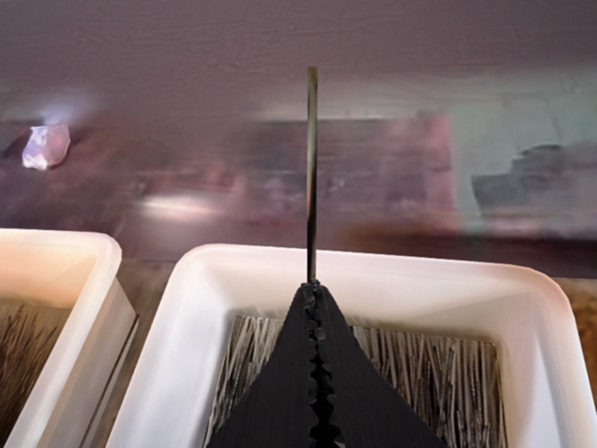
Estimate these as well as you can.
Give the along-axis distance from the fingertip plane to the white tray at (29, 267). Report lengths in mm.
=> About 238 millimetres.
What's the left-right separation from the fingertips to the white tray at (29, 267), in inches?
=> Left 11.8 inches.
